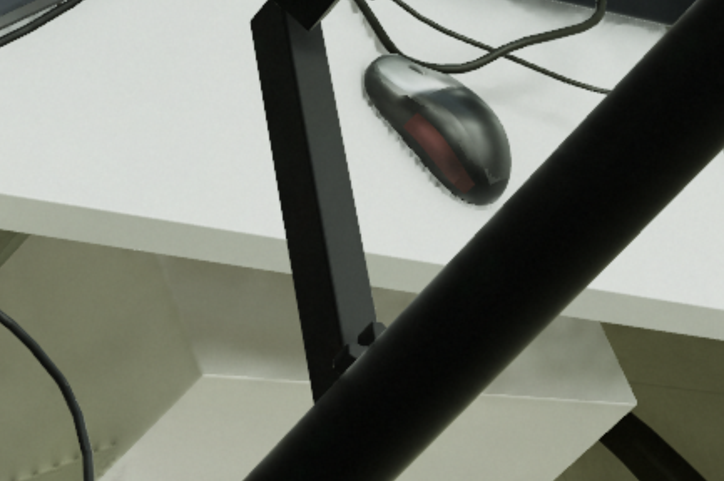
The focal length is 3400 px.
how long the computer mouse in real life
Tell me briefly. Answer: Lengthwise, the computer mouse comes in at around 0.12 m.
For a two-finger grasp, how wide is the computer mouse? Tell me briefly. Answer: From the image, the width of the computer mouse is estimated at 0.05 m.
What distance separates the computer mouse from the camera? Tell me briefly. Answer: In camera coordinates, the computer mouse has a depth of 2.07 m.
